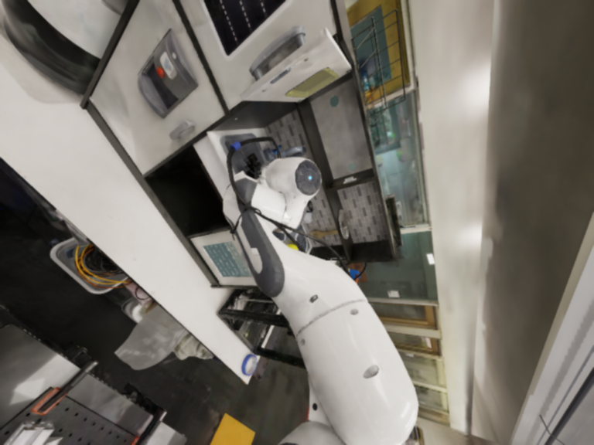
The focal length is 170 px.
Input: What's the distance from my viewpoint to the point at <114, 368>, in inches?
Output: 46.1 in
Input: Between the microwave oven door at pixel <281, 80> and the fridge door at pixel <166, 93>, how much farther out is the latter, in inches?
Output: 7.8 in
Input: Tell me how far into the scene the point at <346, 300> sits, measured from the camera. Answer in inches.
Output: 8.2 in
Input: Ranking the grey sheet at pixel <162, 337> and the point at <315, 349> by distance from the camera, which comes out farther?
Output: the grey sheet at pixel <162, 337>
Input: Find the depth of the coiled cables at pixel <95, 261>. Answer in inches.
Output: 31.4 in
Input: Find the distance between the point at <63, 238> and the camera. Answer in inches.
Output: 32.8 in
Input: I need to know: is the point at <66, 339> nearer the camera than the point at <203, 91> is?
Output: no
